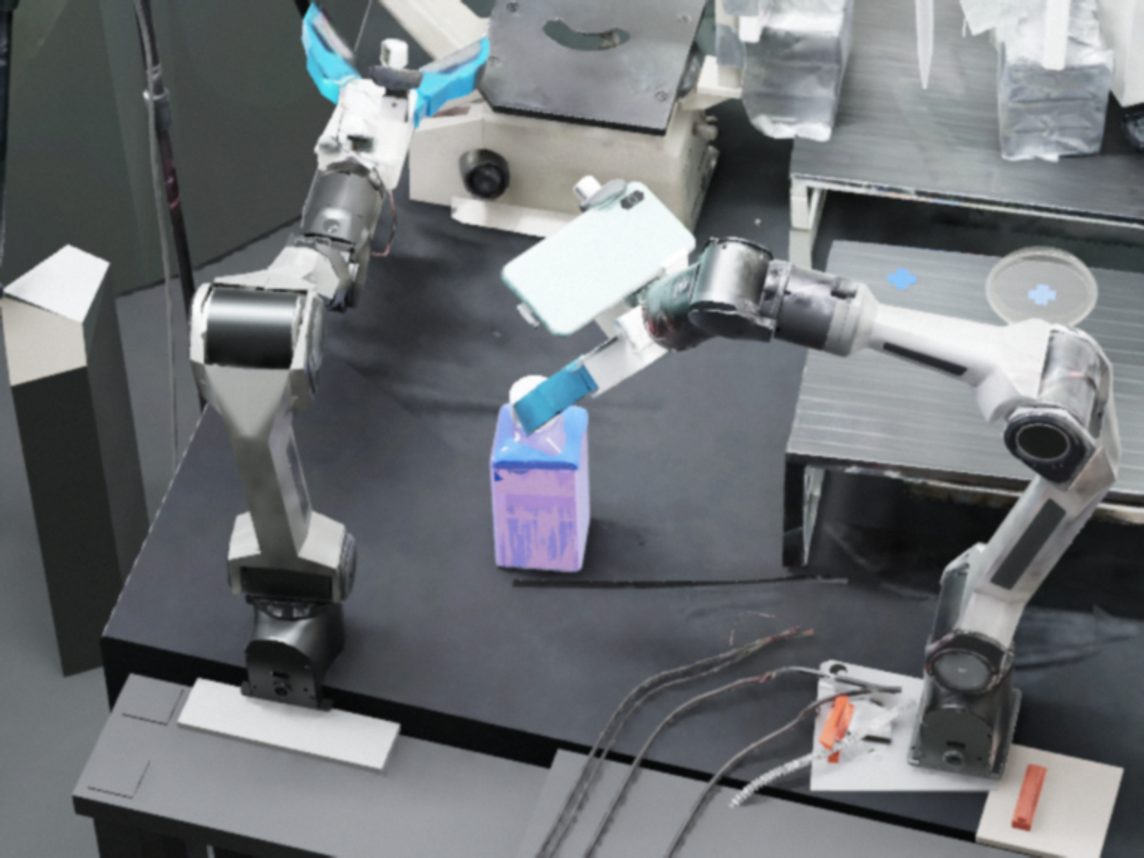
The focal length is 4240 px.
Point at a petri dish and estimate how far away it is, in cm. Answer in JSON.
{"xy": [1055, 285], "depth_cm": 360.3}
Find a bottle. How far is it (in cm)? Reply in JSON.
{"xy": [560, 490], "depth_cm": 352.8}
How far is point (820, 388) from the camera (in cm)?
353.1
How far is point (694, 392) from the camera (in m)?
3.743
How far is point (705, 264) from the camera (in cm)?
315.2
